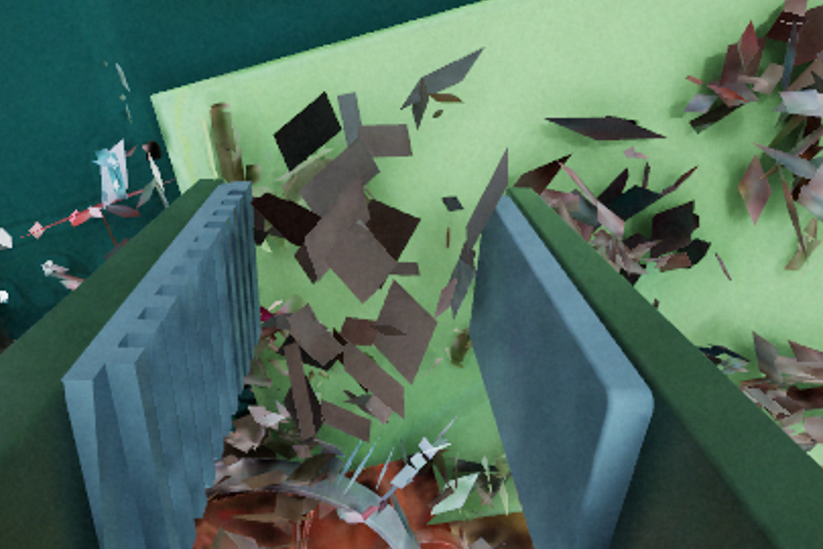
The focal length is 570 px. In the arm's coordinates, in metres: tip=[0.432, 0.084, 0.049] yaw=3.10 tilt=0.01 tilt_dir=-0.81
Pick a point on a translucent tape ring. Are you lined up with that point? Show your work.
Translucent tape ring: pixel (387, 525)
Where the gripper would land: (365, 190)
Offset right in the image: about 0.008 m
Offset up in the image: about -0.087 m
Image right, in the arm's axes = (cos(yaw), sin(yaw)) = (cos(3.10), sin(3.10)) = (-0.999, 0.042)
Image up, in the arm's axes = (-sin(yaw), cos(yaw)) = (-0.042, -0.999)
Move = offset right * image right + offset up * image up = 0.008 * (-0.999, 0.042) + (-0.087) * (-0.042, -0.999) = (-0.004, 0.087) m
Goal = tip + move = (0.432, 0.084) + (-0.004, 0.087) = (0.428, 0.171) m
Distance to move = sqrt((-0.004)^2 + 0.087^2) = 0.087 m
Lined up (within 0.02 m)? 0.087 >= 0.02, so no
